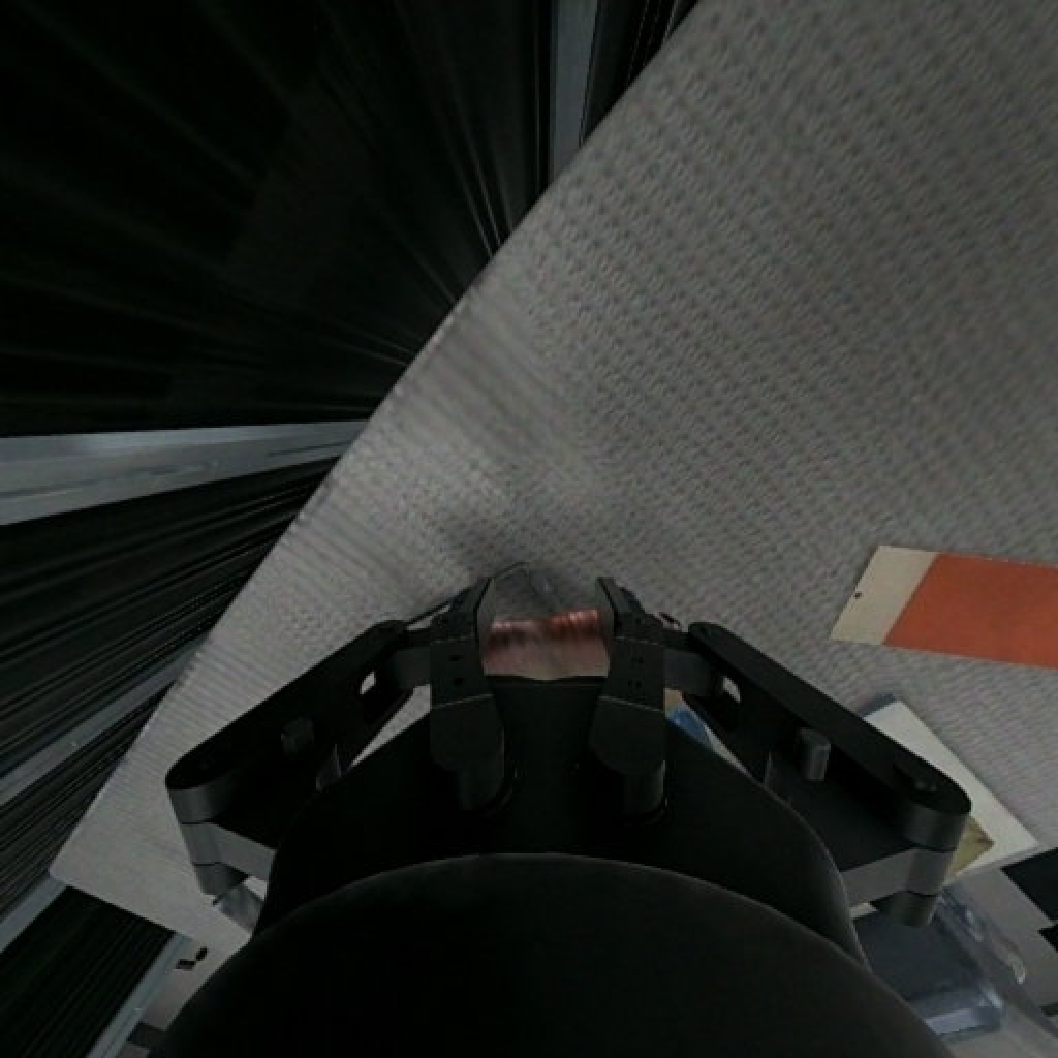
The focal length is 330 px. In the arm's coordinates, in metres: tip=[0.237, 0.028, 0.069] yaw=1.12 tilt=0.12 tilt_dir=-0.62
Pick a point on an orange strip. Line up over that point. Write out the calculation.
Orange strip: at (1001, 625)
Where the gripper would land: (546, 544)
Error right in the picture: about 0.288 m
Error up in the picture: about -0.051 m
Picture right, in the arm's axes = (cos(yaw), sin(yaw)) = (cos(1.12), sin(1.12)) = (0.436, 0.900)
Picture up, in the arm's axes = (-sin(yaw), cos(yaw)) = (-0.900, 0.436)
Move = error right * picture right + error up * picture up = 0.288 * (0.436, 0.900) + (-0.051) * (-0.900, 0.436) = (0.171, 0.237) m
Goal = tip + move = (0.237, 0.028) + (0.171, 0.237) = (0.408, 0.265) m
Length of the move = sqrt(0.171^2 + 0.237^2) = 0.292 m
Lined up to begin with (within 0.02 m)? 0.292 >= 0.02, so no
